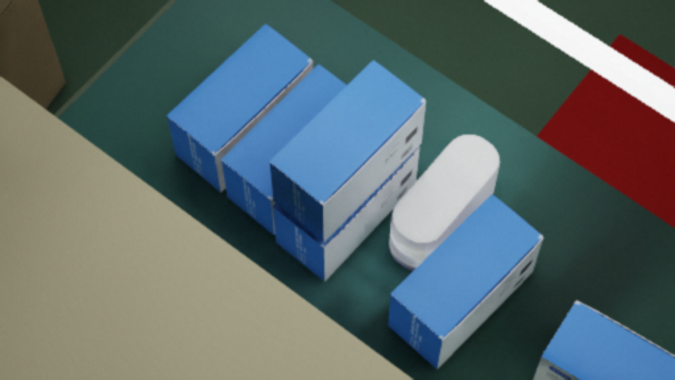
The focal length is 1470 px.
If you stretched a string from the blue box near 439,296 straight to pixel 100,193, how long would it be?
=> 1.5 feet.
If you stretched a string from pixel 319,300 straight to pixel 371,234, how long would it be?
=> 0.4 feet.
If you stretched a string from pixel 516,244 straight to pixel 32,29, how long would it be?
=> 3.9 feet.
